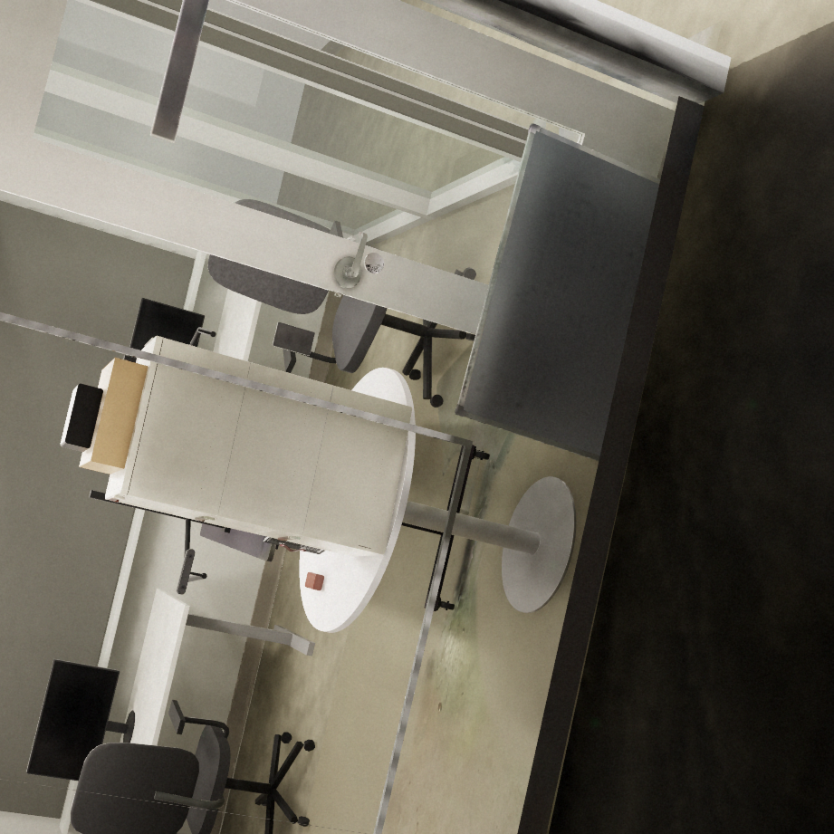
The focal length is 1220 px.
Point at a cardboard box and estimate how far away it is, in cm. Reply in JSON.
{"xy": [116, 377], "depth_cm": 349.7}
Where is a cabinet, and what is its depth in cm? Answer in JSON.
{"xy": [282, 427], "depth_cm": 362.1}
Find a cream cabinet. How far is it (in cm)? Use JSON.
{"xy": [340, 523], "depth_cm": 366.2}
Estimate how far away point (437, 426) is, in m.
5.487
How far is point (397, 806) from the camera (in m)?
4.947
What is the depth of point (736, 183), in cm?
376.4
